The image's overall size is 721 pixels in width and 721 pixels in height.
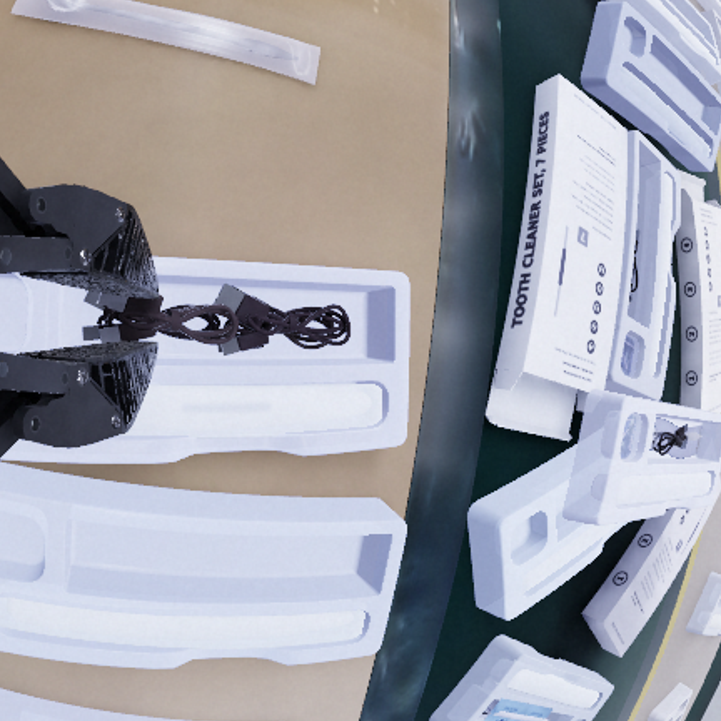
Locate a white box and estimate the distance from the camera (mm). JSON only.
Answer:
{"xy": [559, 307], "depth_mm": 327}

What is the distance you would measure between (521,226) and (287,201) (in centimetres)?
18.3

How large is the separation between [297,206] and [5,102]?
17.4 cm

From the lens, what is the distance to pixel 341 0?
26.3cm

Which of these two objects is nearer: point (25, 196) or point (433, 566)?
point (25, 196)

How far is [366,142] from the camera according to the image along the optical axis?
0.911 ft

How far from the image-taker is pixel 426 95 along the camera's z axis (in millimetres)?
297

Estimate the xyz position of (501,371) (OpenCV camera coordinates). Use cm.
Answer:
(9.7, 0.9, 33.2)

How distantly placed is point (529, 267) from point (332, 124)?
0.167 metres

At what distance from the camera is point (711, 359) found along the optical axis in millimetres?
457

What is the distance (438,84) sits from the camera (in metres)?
0.301

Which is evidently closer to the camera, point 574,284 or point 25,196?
point 25,196

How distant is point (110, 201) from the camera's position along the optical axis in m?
0.128

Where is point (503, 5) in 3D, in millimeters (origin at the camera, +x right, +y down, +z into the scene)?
(136, -301, 339)

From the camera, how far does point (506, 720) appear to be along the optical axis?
342 mm

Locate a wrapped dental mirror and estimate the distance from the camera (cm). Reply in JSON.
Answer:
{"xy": [80, 4], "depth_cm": 18.1}

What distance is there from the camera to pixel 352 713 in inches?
12.04

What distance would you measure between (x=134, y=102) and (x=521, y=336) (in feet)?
0.915

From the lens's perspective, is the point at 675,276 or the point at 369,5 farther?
the point at 675,276
